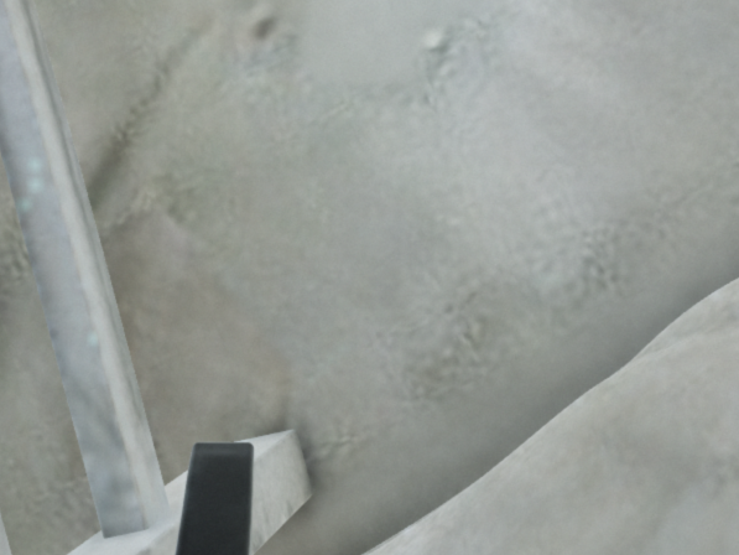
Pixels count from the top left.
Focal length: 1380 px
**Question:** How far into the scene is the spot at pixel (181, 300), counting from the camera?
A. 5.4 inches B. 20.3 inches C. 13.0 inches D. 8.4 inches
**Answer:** B

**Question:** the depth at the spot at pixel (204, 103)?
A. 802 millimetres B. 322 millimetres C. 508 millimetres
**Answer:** C

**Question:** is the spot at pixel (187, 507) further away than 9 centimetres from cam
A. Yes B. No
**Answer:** A

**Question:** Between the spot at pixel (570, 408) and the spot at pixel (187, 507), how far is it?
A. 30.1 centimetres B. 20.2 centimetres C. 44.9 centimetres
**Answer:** A

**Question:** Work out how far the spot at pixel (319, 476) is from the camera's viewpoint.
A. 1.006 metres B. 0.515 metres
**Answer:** B

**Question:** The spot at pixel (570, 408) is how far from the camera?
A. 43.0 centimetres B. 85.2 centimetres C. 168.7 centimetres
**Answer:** A

